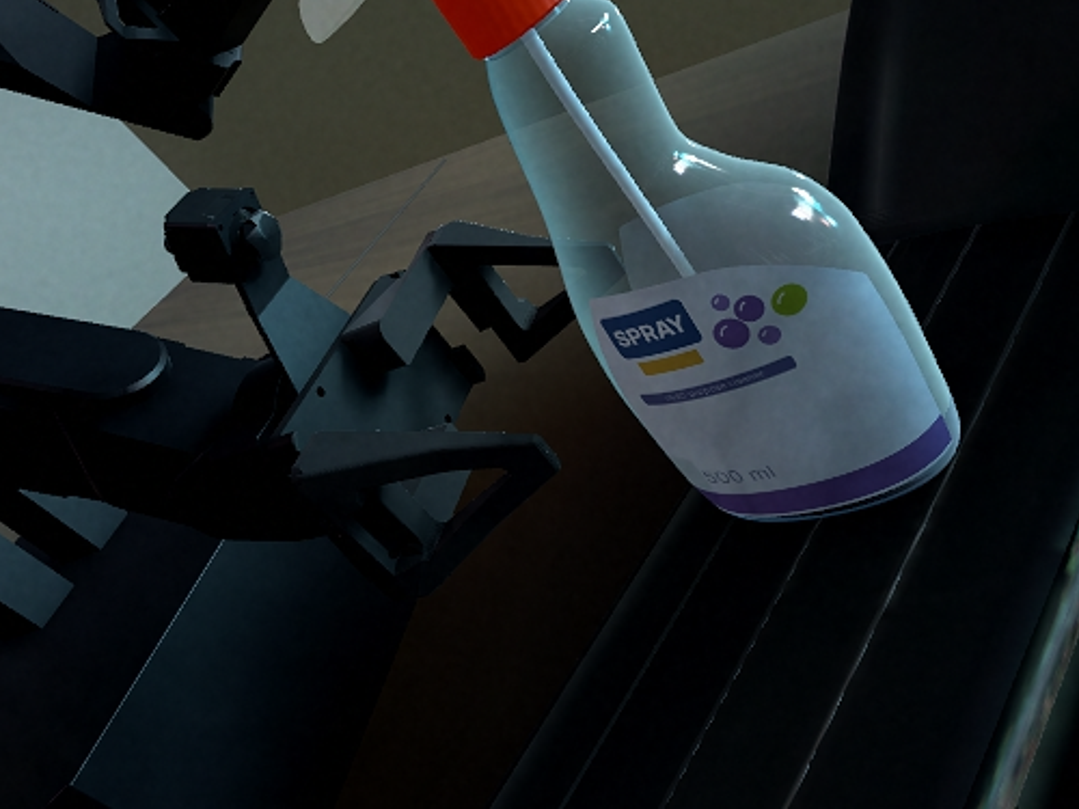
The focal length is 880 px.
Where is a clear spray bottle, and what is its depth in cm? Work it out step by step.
Location: (810, 413)
Opposite edges: (593, 353), (819, 183)
Size in pixels = √((819 − 593)² + (353 − 183)²) = 283 px
Physical size ≈ 8.3 cm
Distance from the camera = focal length × physical size / size in pixels = 880 × 8.3 / 283 = 25.8 cm
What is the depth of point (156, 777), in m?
0.628
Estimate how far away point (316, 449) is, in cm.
27.7
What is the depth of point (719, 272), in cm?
23.3
